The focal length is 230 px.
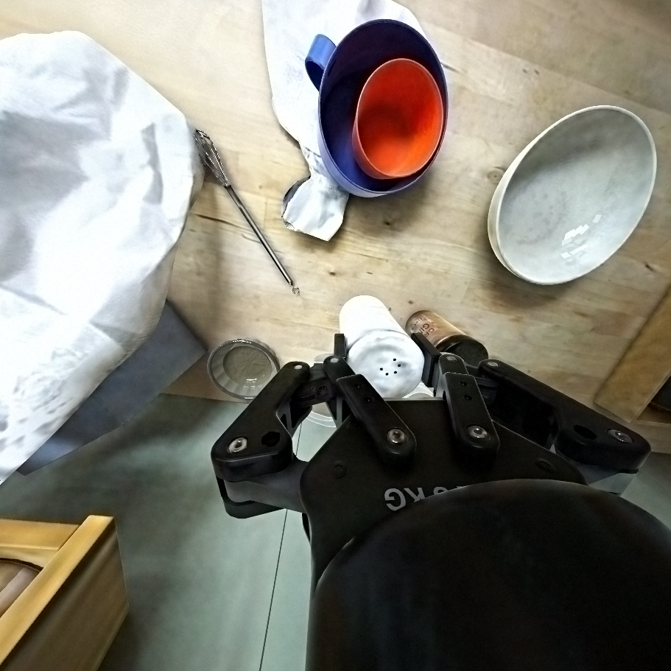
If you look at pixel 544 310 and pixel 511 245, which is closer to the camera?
pixel 511 245

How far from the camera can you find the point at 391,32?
155mm

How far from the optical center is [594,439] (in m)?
0.073

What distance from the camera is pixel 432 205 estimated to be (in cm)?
24.3

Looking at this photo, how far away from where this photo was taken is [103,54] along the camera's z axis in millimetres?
159

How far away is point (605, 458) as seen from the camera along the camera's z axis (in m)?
0.070

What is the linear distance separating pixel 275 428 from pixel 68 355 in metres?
0.167

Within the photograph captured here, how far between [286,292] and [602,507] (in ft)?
0.903

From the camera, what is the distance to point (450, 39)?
0.624 ft

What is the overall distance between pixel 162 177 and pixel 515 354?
455 mm

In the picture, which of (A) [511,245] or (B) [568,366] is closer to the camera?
(A) [511,245]

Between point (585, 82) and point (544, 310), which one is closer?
point (585, 82)

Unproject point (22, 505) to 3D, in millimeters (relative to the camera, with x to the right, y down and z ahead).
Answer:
(-261, 140, 202)

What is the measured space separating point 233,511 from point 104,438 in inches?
11.85

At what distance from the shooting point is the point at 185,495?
230mm

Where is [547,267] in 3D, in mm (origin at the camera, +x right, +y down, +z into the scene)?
(240, -80, 245)

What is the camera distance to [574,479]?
2.47 inches
